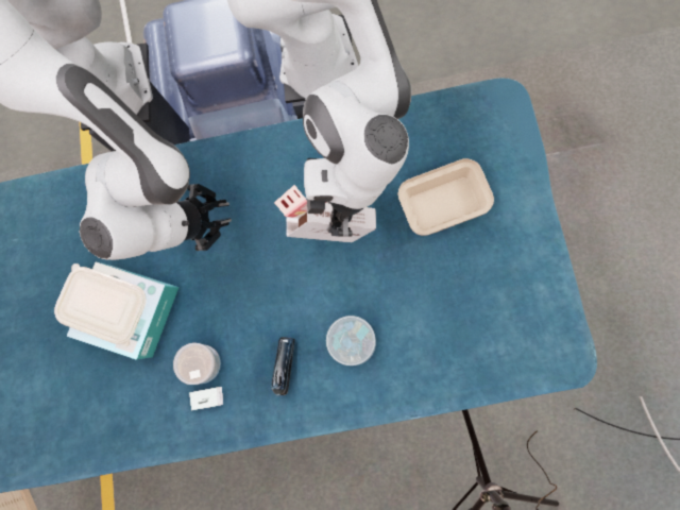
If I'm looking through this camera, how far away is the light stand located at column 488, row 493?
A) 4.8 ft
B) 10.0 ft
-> A) 4.8 ft
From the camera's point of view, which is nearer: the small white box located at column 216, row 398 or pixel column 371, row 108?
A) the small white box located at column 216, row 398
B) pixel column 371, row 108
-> B) pixel column 371, row 108
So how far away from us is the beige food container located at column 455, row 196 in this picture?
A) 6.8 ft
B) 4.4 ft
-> B) 4.4 ft
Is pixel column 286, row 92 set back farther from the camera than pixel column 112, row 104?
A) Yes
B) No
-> A) Yes
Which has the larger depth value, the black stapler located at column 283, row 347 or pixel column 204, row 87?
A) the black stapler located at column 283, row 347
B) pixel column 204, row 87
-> B) pixel column 204, row 87
